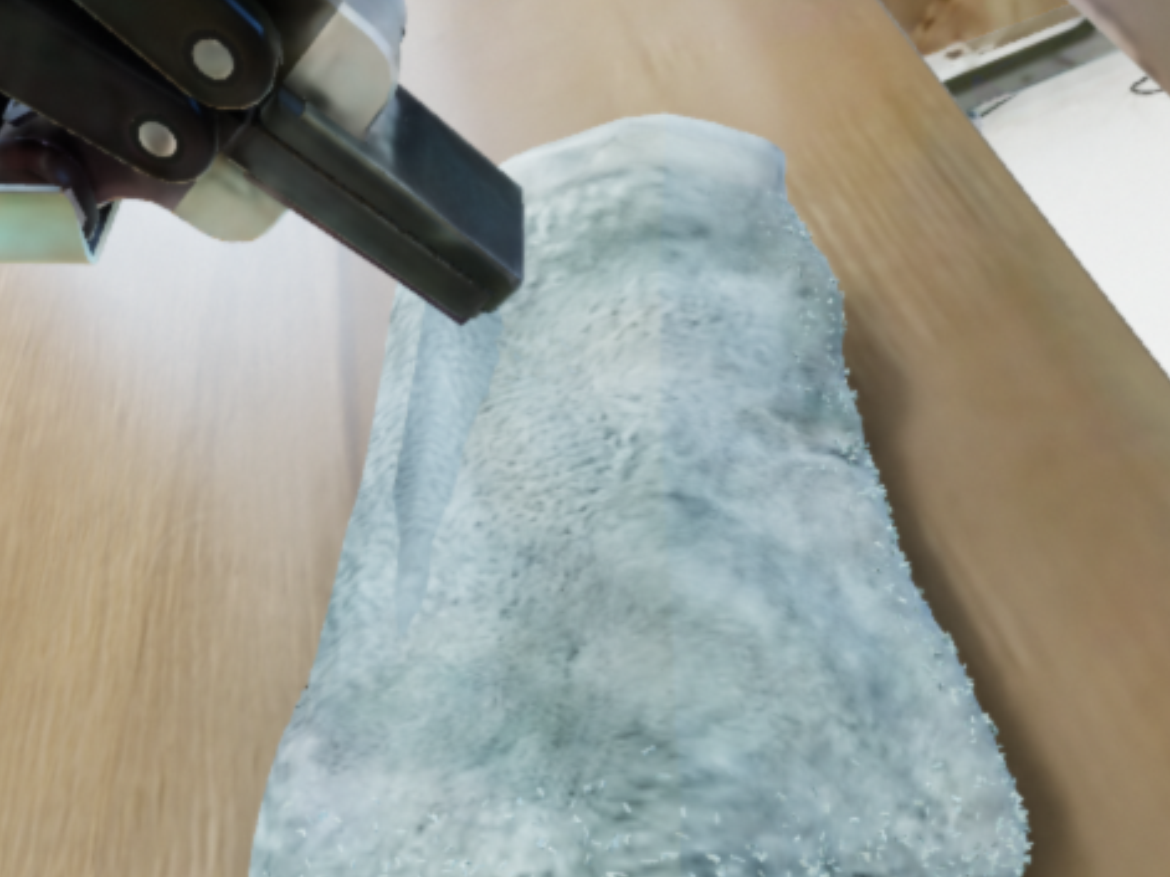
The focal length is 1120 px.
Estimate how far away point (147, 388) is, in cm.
30.2
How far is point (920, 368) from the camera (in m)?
0.229
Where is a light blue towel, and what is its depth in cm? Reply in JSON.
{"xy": [644, 776], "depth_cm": 13.6}
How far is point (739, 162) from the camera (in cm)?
22.1
